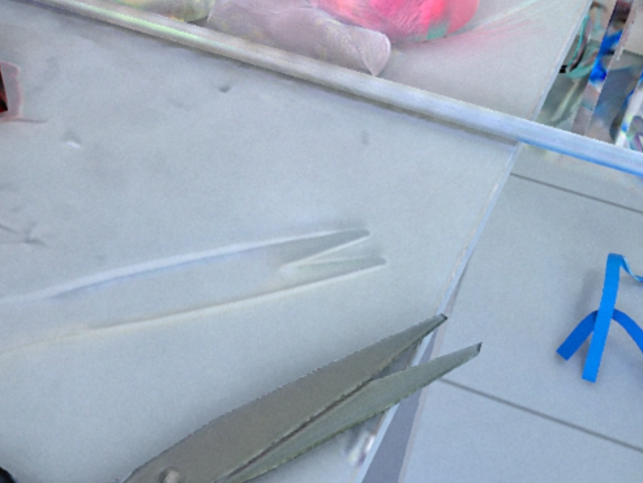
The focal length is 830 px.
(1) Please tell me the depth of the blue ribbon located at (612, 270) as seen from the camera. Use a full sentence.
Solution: The camera is separated from the blue ribbon located at (612, 270) by 107.1 cm.
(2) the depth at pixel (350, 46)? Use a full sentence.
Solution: The range from the camera to pixel (350, 46) is 29.4 cm.
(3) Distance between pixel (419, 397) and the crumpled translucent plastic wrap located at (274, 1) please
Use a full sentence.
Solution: The estimated distance from the crumpled translucent plastic wrap located at (274, 1) to pixel (419, 397) is 36.6 cm.
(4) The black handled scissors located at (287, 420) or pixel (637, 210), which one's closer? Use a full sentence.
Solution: Comparing how far pixel (637, 210) and the black handled scissors located at (287, 420) are from the camera, the nearer is the black handled scissors located at (287, 420).
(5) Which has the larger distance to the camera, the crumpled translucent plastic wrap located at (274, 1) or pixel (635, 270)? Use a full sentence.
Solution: Of the crumpled translucent plastic wrap located at (274, 1) and pixel (635, 270), the more remote from the camera is pixel (635, 270).
